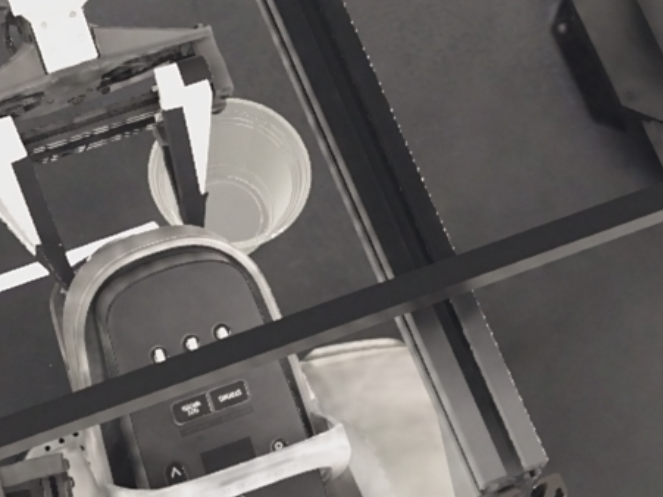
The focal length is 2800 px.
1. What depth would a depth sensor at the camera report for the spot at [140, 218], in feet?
5.6 feet
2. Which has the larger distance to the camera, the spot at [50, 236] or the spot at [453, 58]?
the spot at [453, 58]
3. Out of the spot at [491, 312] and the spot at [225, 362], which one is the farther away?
the spot at [491, 312]
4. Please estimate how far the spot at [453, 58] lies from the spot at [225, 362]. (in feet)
3.3 feet
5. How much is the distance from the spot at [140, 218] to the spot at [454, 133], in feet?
0.7 feet
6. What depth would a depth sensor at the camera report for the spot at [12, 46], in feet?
4.8 feet
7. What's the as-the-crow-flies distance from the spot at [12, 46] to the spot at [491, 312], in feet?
1.3 feet
